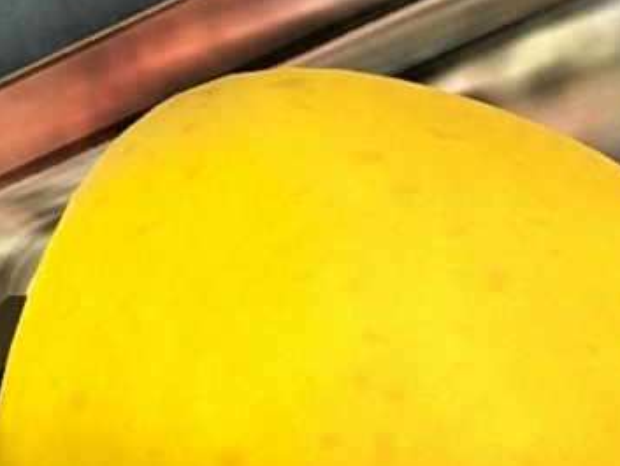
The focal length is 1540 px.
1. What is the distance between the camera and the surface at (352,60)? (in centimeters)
17.8
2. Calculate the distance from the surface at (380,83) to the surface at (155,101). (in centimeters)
4.5
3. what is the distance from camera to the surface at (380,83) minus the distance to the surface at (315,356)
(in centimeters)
2.7
